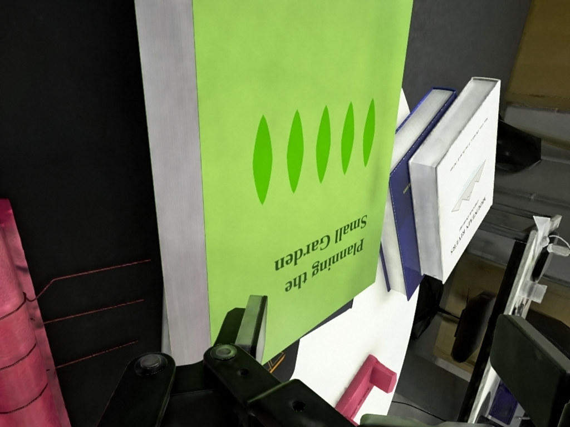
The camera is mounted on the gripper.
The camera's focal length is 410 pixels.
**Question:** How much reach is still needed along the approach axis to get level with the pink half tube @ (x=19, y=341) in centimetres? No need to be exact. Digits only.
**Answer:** 2

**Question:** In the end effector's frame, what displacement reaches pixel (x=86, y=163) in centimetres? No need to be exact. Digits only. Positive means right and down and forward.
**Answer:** -15, -5, 7

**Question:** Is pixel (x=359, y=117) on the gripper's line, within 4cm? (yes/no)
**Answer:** no

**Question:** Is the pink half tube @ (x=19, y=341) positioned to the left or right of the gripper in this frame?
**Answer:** left

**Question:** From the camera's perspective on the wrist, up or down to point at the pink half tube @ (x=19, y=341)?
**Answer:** down

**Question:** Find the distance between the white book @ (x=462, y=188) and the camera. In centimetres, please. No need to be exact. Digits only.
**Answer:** 54

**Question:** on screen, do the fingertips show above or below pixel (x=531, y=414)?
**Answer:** above

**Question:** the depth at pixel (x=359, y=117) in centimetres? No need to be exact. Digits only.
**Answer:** 26

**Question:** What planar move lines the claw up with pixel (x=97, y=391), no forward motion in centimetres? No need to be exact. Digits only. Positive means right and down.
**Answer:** -17, 11

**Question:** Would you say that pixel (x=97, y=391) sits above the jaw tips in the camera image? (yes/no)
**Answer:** no

